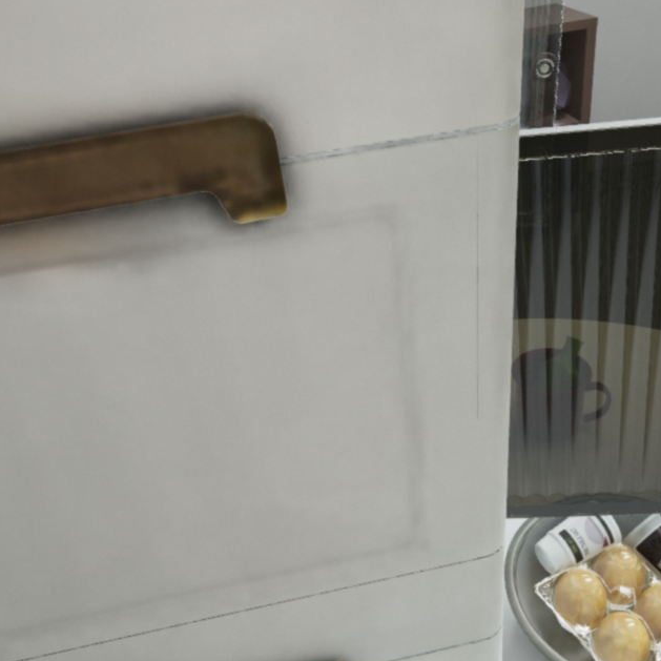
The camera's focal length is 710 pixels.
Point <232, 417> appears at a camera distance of 26.0 centimeters.
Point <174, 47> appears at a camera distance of 18.7 centimeters.
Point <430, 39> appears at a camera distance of 19.5 centimeters.
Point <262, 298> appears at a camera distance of 23.5 centimeters.
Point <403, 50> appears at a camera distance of 19.6 centimeters.
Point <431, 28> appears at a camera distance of 19.4 centimeters.
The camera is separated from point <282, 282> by 23.3 centimeters.
